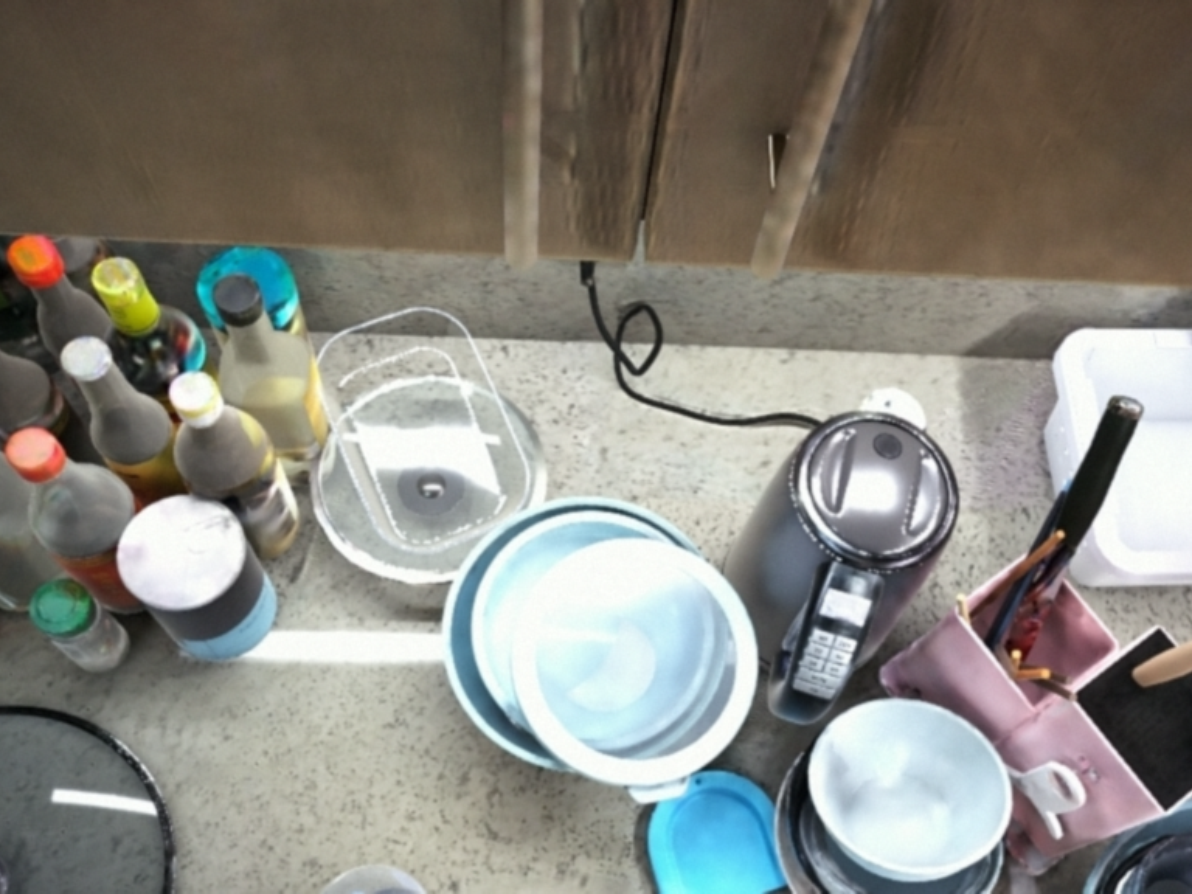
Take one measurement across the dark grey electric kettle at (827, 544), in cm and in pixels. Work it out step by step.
Real size ≈ 13.5 cm
Endpoints: (760, 498), (910, 602)
Size in the image = sqrt((910 - 760)^2 + (602 - 498)^2) = 183 px
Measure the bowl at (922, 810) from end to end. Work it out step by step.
Real size ≈ 14.9 cm
Endpoints: (861, 704), (958, 870)
Size in the image = sqrt((958 - 861)^2 + (870 - 704)^2) = 192 px
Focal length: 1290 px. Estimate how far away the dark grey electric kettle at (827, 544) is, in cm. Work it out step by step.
Distance = focal length * real size / size in the image = 1290 * 13.5 / 183 = 95.2 cm
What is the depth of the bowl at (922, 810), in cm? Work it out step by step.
Distance = focal length * real size / size in the image = 1290 * 14.9 / 192 = 100.1 cm
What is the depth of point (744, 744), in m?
1.067
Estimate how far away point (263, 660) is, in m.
1.037
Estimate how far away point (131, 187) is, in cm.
49.3
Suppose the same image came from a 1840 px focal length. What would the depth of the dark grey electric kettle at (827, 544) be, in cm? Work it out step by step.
Distance = focal length * real size / size in the image = 1840 * 13.5 / 183 = 135.7 cm
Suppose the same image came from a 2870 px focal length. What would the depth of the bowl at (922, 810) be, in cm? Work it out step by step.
Distance = focal length * real size / size in the image = 2870 * 14.9 / 192 = 222.7 cm
